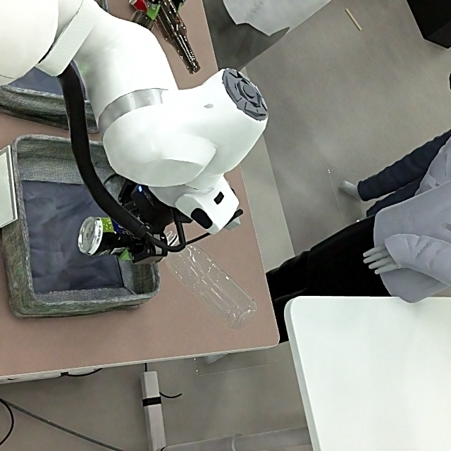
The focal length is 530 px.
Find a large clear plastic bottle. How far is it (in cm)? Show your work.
Pixel: (220, 299)
Opposite edges: (197, 298), (224, 270)
Size in the image = √((224 − 197)² + (298 − 270)²) = 39 px
Real size ≈ 7.5 cm
Distance = focal length × real size / size in the image = 530 × 7.5 / 39 = 101.9 cm
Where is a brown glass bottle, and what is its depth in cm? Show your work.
Pixel: (180, 43)
Opposite edges: (167, 42), (186, 32)
Size in the image = √((186 − 167)² + (42 − 32)²) = 21 px
Real size ≈ 4.5 cm
Distance = focal length × real size / size in the image = 530 × 4.5 / 21 = 113.6 cm
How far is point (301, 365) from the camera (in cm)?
116.4
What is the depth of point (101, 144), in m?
0.932
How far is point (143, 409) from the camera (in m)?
1.822
